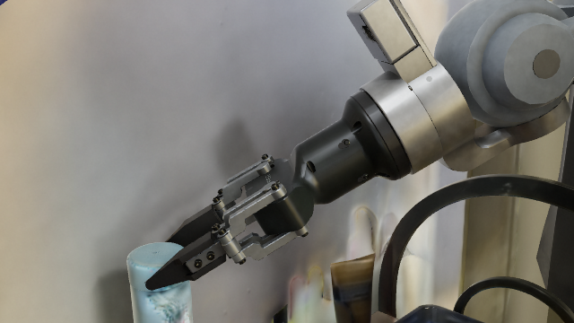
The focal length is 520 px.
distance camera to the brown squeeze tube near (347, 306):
62.2 cm
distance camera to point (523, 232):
148.8 cm
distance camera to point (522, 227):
147.4 cm
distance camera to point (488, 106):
36.1 cm
